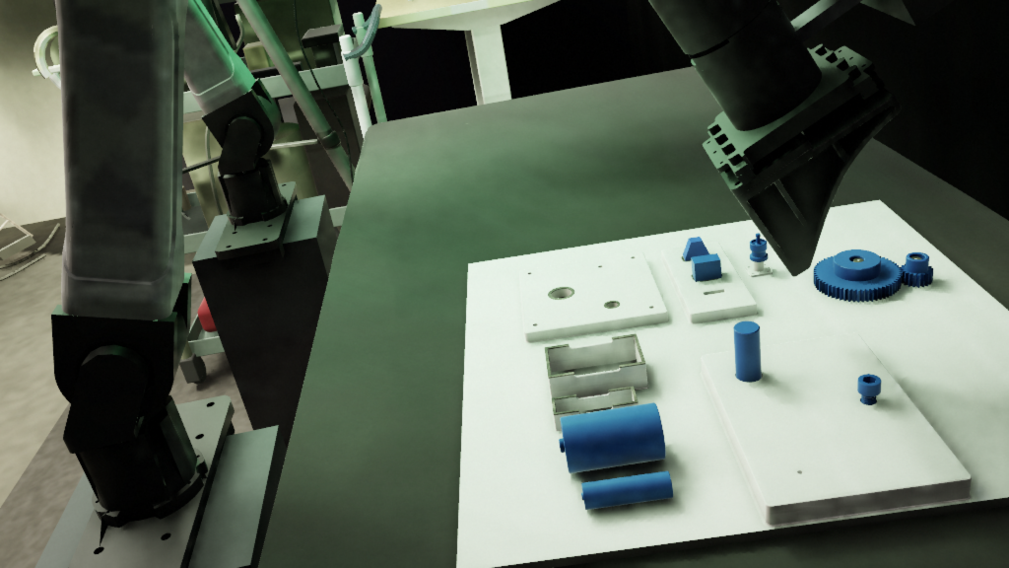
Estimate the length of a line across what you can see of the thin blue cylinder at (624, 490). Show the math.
Actual size ≈ 5.0 cm
Opposite edges: (581, 496), (671, 484)
Size in the image = √((671 − 581)² + (496 − 484)²) = 91 px
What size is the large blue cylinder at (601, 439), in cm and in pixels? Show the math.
Actual size ≈ 6.1 cm
Opposite edges: (559, 446), (663, 430)
Size in the image = √((663 − 559)² + (446 − 430)²) = 105 px
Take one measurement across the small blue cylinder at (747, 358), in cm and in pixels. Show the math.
Actual size ≈ 3.9 cm
Opposite edges: (746, 321), (749, 382)
Size in the image = √((749 − 746)² + (382 − 321)²) = 61 px
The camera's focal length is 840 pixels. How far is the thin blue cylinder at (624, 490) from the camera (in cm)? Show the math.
Distance = focal length × actual size / size in the image = 840 × 5.0 / 91 = 46.2 cm
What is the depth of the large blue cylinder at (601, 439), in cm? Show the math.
Distance = focal length × actual size / size in the image = 840 × 6.1 / 105 = 48.8 cm
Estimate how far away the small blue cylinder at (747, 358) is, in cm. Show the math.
Distance = focal length × actual size / size in the image = 840 × 3.9 / 61 = 53.7 cm
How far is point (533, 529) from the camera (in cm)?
46.7
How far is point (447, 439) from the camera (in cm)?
56.4
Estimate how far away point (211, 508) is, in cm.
54.3
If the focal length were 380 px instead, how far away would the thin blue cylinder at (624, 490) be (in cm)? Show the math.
Distance = focal length × actual size / size in the image = 380 × 5.0 / 91 = 20.9 cm
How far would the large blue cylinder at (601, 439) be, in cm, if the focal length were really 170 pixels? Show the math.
Distance = focal length × actual size / size in the image = 170 × 6.1 / 105 = 9.9 cm
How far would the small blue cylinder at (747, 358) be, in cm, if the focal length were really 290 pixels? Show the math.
Distance = focal length × actual size / size in the image = 290 × 3.9 / 61 = 18.5 cm
